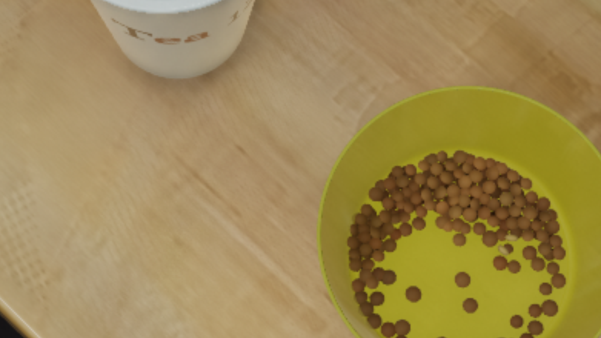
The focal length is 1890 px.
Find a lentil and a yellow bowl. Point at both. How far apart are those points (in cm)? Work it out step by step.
Lentil: at (403, 200), depth ~ 76.7 cm
Yellow bowl: at (537, 148), depth ~ 76.1 cm
Difference in the image plane ~ 5.8 cm
Depth difference = 76.7 - 76.1 = 0.6 cm
Straight-line distance = sqrt(difference in the image plane**2 + depth difference**2) = sqrt(5.8**2 + 0.6**2) = 5.8 cm
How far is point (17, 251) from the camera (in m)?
0.763
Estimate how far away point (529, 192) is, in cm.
76.8
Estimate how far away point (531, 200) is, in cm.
76.7
